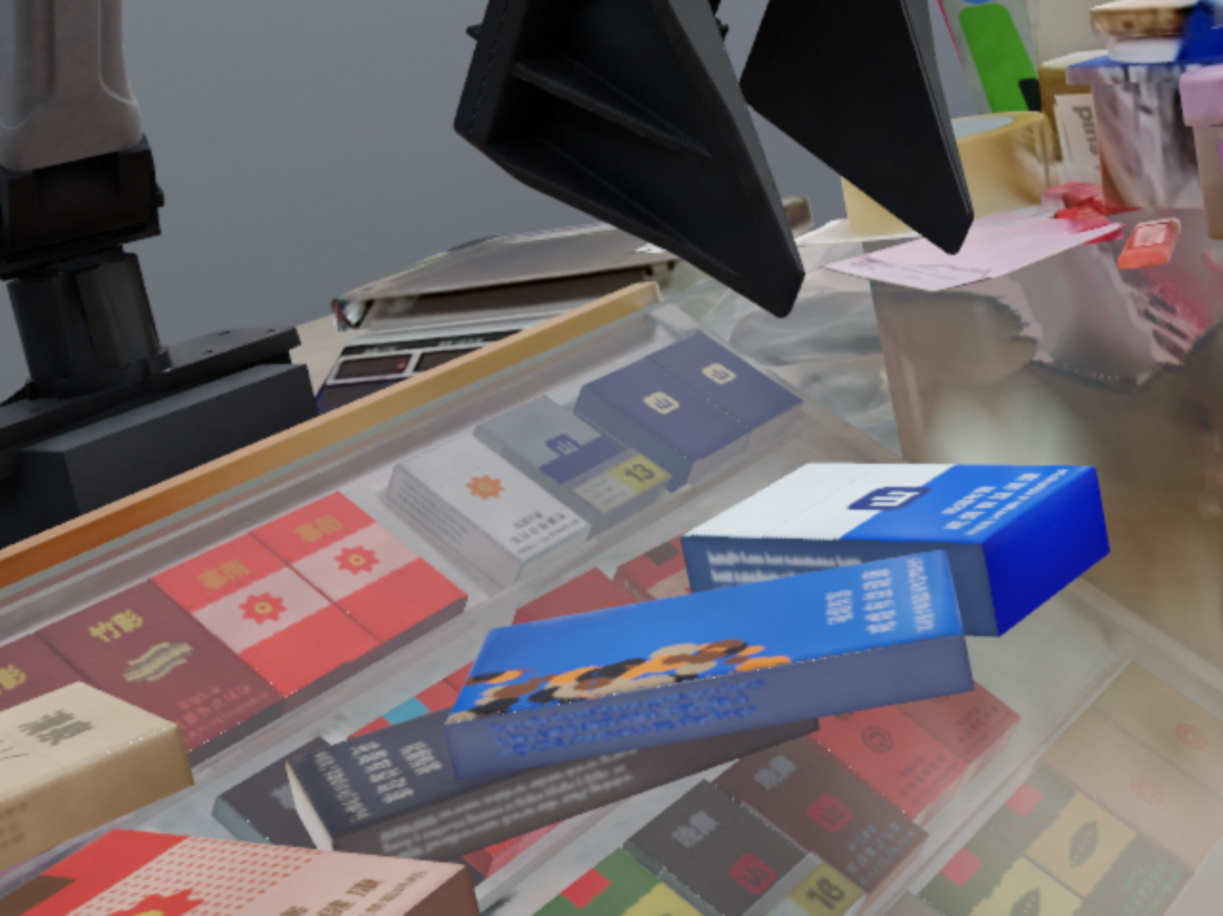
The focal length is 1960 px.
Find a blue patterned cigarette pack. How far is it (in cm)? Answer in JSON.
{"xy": [919, 652], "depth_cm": 36.6}
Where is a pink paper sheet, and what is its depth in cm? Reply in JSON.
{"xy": [982, 253], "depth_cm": 88.0}
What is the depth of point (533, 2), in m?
0.421
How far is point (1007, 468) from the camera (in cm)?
47.0
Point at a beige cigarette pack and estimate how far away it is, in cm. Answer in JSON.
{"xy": [45, 750], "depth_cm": 42.8}
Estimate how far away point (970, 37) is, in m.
1.119
